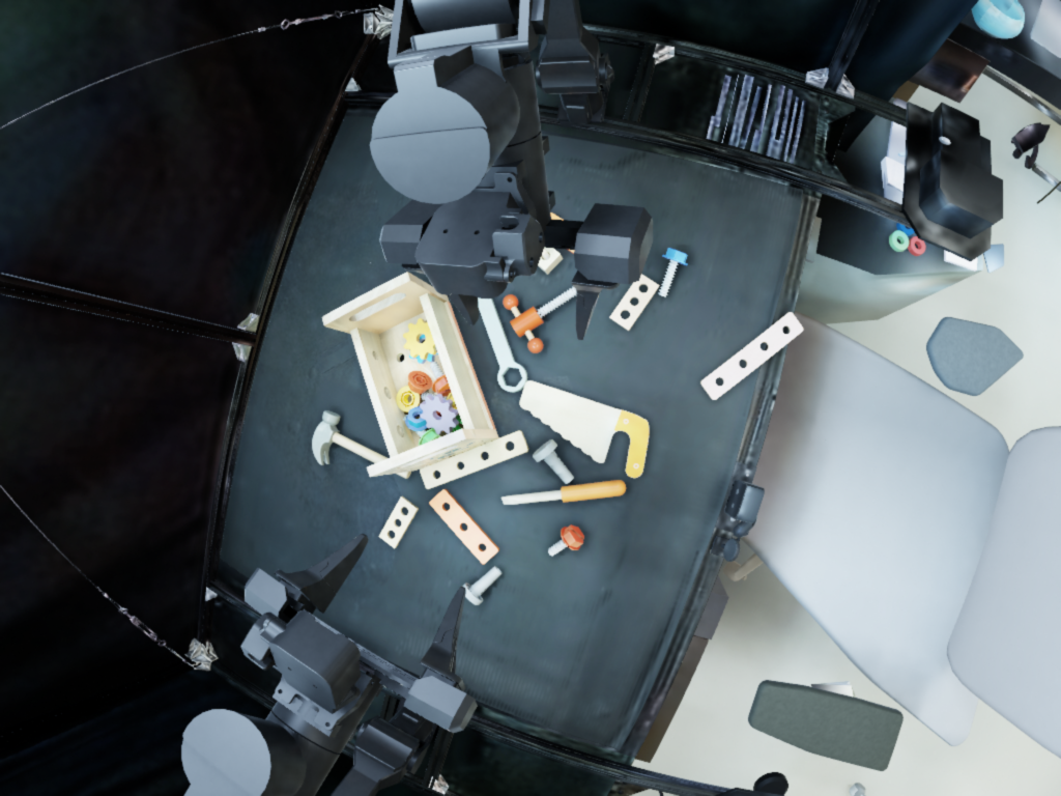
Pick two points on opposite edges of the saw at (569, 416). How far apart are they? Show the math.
Physical size ≈ 17.2 cm
Edges: (521, 395), (646, 451)
Apparent size = √((646 - 521)² + (451 - 395)²) = 137 px
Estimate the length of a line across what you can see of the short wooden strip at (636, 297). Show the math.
Physical size ≈ 6.9 cm
Edges: (618, 324), (649, 279)
Apparent size = √((649 - 618)² + (324 - 279)²) = 55 px
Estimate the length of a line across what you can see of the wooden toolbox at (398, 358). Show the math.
Physical size ≈ 21.6 cm
Edges: (373, 289), (436, 462)
Apparent size = √((436 - 373)² + (462 - 289)²) = 184 px
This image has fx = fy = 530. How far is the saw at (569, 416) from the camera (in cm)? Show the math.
Distance = focal length · physical size / apparent size = 530 · 17.2 / 137 = 66.5 cm
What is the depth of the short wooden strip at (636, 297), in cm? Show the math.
Distance = focal length · physical size / apparent size = 530 · 6.9 / 55 = 66.5 cm
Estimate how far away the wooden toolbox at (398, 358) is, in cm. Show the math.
Distance = focal length · physical size / apparent size = 530 · 21.6 / 184 = 62.2 cm
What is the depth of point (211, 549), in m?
0.758
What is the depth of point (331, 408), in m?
0.735
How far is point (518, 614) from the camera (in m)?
0.663
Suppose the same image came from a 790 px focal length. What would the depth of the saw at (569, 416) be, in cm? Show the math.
Distance = focal length · physical size / apparent size = 790 · 17.2 / 137 = 99.2 cm
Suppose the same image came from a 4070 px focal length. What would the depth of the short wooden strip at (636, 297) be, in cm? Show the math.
Distance = focal length · physical size / apparent size = 4070 · 6.9 / 55 = 510.6 cm
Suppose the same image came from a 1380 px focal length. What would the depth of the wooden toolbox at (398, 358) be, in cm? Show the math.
Distance = focal length · physical size / apparent size = 1380 · 21.6 / 184 = 162.0 cm
